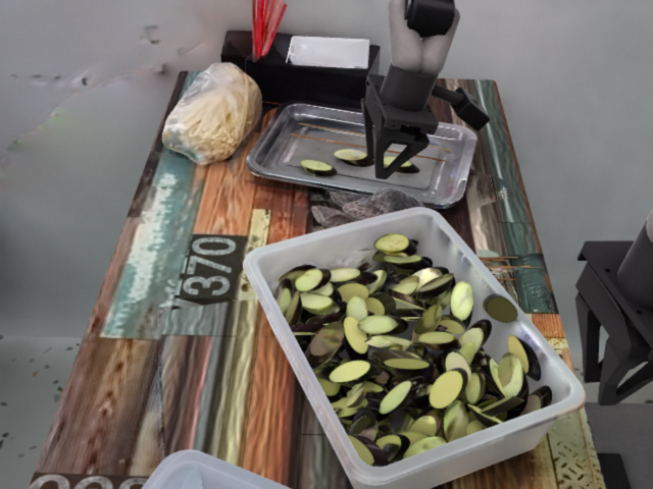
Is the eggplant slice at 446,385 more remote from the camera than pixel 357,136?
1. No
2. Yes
1
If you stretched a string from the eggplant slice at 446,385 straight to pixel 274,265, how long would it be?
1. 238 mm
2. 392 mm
1
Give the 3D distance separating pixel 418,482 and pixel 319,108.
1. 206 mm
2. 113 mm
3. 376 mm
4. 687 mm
4
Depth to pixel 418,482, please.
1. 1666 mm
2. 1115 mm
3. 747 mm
3
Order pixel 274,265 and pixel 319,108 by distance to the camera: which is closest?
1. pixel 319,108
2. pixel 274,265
2
